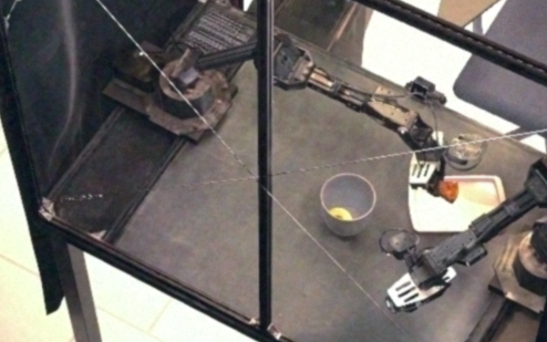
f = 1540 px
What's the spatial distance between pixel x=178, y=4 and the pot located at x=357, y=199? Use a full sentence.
The 3D distance between pixel x=178, y=4 and the pot located at x=357, y=199 comes to 0.75m.
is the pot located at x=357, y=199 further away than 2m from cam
yep
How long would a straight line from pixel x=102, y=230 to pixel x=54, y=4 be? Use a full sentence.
Pixel x=102, y=230 and pixel x=54, y=4 sit about 0.59m from each other.
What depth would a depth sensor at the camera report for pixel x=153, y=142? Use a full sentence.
In camera coordinates, pixel x=153, y=142 has a depth of 3.66m.
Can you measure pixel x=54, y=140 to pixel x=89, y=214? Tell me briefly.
Straight-line distance, pixel x=54, y=140 to pixel x=89, y=214: 0.19m.
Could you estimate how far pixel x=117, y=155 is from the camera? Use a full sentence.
The scene depth at pixel x=117, y=155 is 3.64m.
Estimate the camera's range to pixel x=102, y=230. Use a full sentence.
The distance from the camera to pixel x=102, y=230 is 3.52m.
